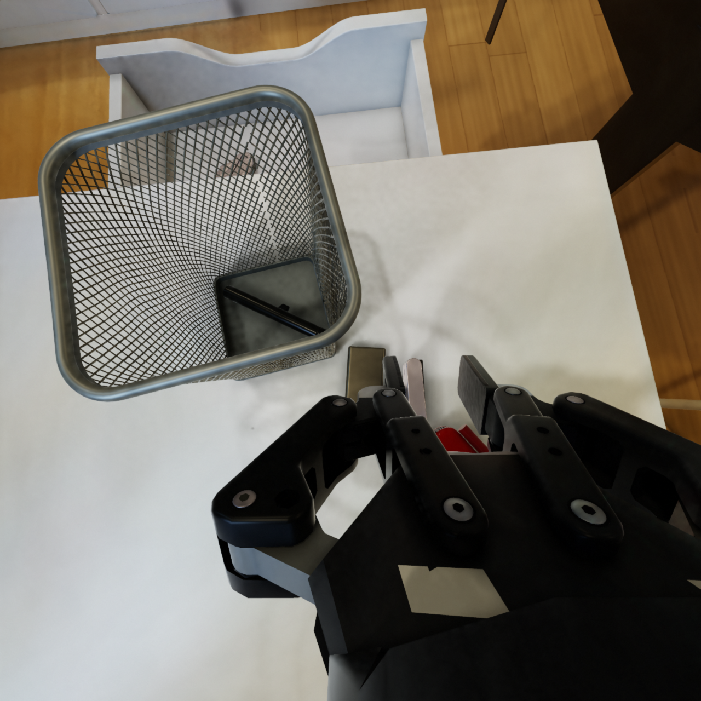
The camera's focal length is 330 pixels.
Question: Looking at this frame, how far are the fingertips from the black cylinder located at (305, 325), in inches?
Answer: 3.2

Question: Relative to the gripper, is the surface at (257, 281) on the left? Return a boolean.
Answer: True

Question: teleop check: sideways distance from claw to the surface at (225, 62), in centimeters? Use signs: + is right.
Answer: -17.7

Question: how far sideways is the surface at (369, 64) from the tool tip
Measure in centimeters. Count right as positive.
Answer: -2.9

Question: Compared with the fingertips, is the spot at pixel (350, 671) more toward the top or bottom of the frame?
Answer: Bottom

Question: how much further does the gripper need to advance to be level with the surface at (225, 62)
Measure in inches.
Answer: 10.2

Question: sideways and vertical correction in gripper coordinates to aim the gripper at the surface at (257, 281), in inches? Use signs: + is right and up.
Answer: -4.1, 1.4

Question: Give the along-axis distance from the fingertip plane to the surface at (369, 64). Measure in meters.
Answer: 0.282

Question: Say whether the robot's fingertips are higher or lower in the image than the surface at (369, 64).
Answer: Lower

